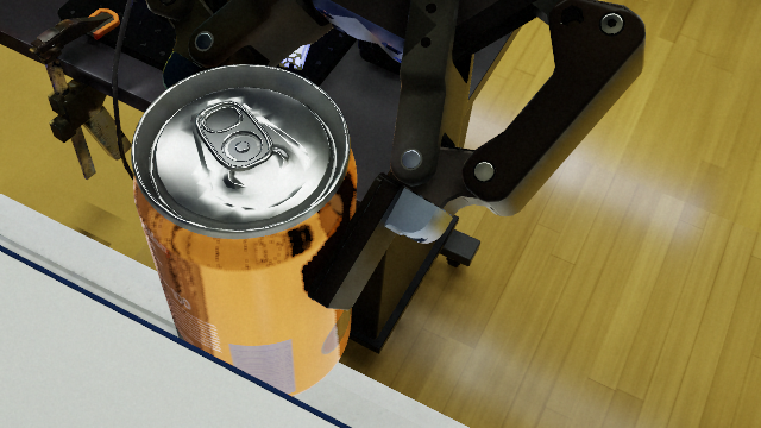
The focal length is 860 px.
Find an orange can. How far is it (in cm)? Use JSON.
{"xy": [251, 146], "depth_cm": 21.6}
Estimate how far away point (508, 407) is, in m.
1.691
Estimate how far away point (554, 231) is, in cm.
194.5
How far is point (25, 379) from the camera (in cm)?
7.4
